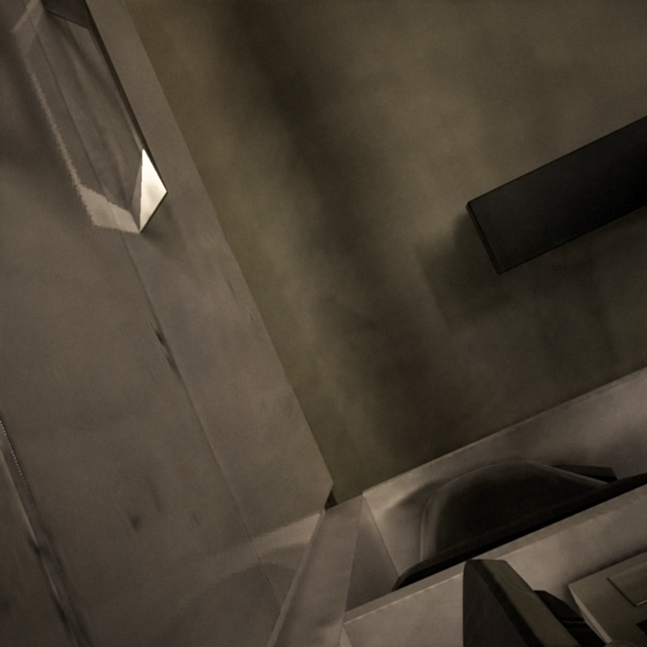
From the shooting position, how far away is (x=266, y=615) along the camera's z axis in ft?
1.14

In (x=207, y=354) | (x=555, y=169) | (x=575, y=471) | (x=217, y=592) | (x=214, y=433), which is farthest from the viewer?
(x=555, y=169)

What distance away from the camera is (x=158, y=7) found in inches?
36.13

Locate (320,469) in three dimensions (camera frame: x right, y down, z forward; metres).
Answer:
(-0.003, 0.153, 0.710)

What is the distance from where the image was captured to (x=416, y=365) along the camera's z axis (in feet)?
2.83

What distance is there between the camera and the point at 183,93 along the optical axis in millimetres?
909

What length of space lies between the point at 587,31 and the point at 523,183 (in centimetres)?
26.3

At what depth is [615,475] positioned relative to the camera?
0.61 metres

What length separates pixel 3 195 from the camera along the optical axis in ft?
0.87

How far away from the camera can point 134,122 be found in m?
0.43

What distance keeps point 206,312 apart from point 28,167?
227mm

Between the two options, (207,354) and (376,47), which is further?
(376,47)

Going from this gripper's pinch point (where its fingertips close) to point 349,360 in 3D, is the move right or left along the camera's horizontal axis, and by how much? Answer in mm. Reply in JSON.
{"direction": "right", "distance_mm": 52}

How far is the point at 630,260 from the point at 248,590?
69.1cm

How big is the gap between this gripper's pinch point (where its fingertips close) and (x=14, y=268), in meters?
0.17

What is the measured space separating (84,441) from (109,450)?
0.02 meters

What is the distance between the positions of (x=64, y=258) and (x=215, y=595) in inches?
6.35

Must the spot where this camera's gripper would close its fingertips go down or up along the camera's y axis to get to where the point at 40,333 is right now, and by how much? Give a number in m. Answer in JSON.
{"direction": "up", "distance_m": 0.047}

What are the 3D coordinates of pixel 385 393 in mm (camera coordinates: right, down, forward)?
(79, 89, 865)

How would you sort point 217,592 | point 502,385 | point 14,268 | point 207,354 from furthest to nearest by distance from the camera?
point 502,385
point 207,354
point 217,592
point 14,268

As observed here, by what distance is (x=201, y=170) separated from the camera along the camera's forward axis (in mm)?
901

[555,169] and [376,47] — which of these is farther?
[376,47]

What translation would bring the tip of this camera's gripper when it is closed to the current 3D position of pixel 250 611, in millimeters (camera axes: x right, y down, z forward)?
(-17, 89, 199)

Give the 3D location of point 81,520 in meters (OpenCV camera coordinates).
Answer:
(-0.078, 0.063, 0.218)

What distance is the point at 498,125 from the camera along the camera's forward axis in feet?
2.85

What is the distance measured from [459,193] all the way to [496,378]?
0.789 ft

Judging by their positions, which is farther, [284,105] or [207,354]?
[284,105]
